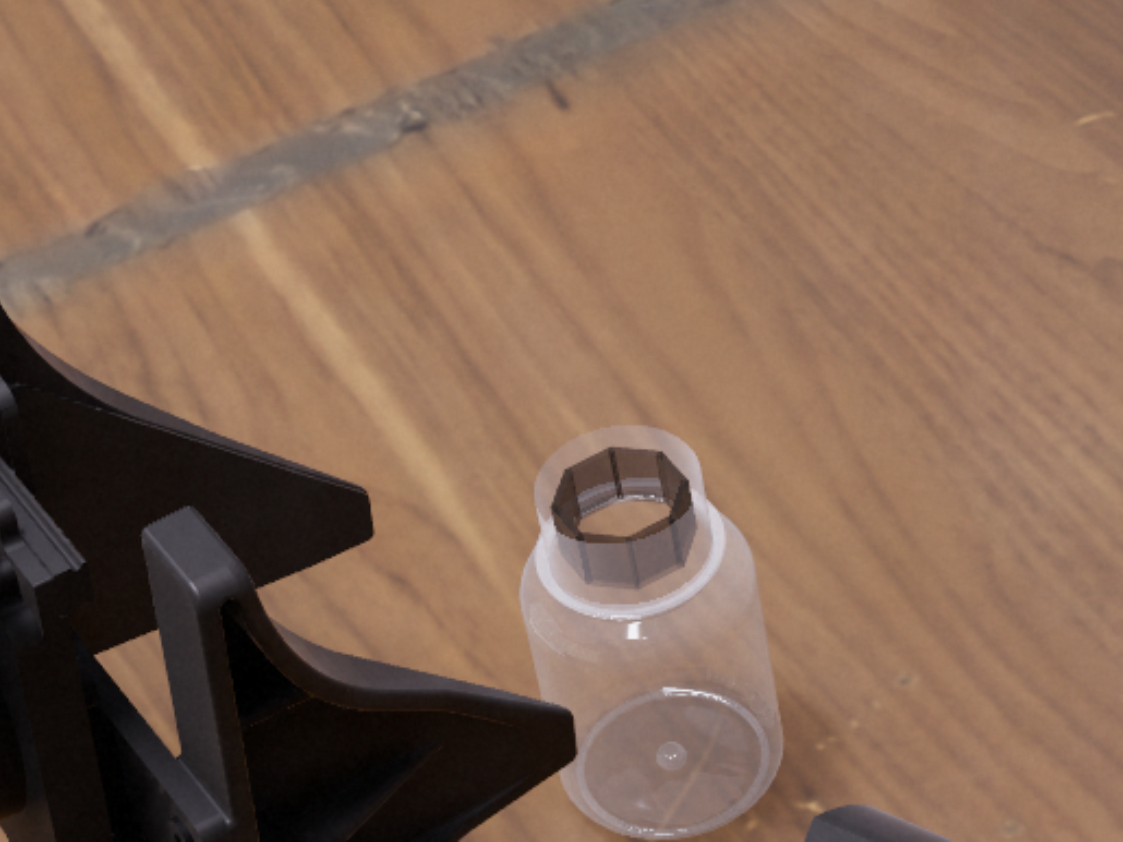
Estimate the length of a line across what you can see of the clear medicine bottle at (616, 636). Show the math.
True size: about 4.5 cm
Endpoints: (532, 651), (762, 612)
Apparent size = sqrt((762 - 532)^2 + (651 - 612)^2) = 233 px
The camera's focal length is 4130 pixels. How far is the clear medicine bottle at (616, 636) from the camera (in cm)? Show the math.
Depth = focal length * true size / apparent size = 4130 * 4.5 / 233 = 79.8 cm
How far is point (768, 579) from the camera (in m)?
0.862
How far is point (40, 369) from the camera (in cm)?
75.7
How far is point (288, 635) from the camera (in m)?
0.702
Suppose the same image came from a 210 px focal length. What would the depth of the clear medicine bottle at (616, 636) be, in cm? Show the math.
Depth = focal length * true size / apparent size = 210 * 4.5 / 233 = 4.1 cm
